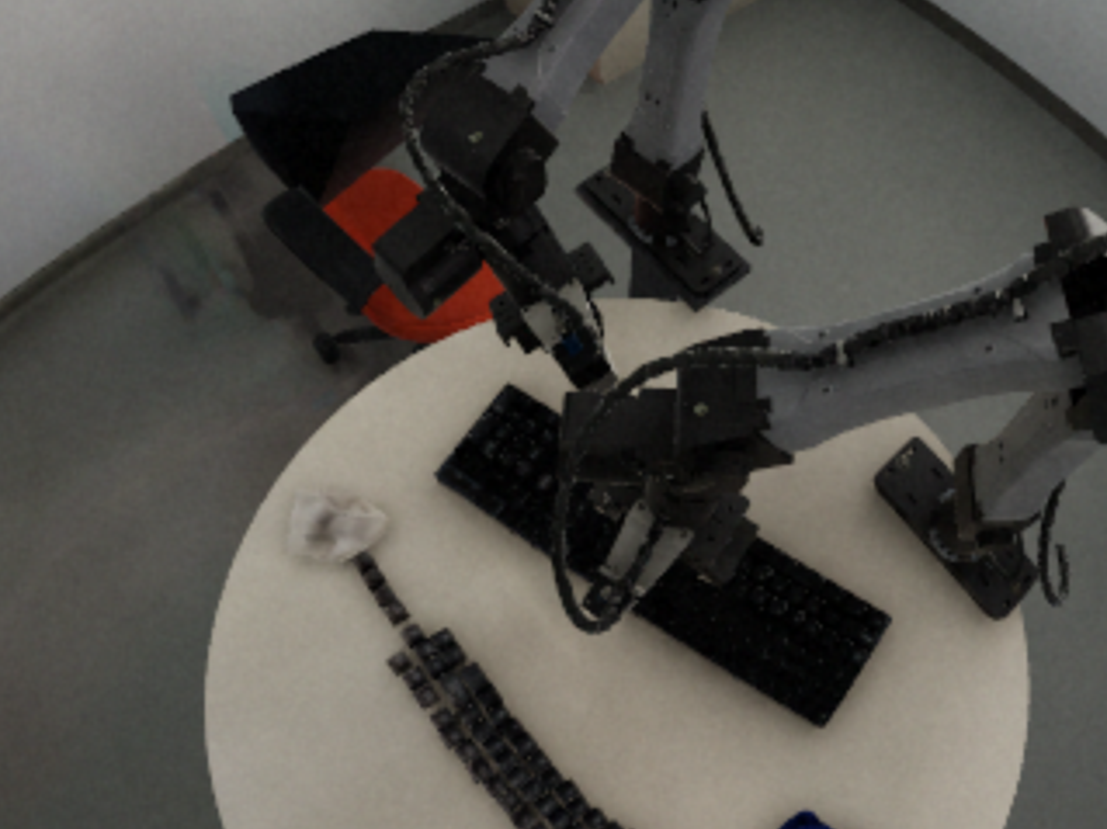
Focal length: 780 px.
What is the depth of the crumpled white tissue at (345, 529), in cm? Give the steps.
Physical size ≈ 9.0 cm
Edges: (291, 520), (381, 536)
Size in pixels = √((381 - 291)² + (536 - 520)²) = 91 px
Depth = focal length × physical size / size in pixels = 780 × 9.0 / 91 = 77.1 cm
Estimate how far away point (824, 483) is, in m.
0.71
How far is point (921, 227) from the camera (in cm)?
168.1
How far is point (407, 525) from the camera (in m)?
0.74
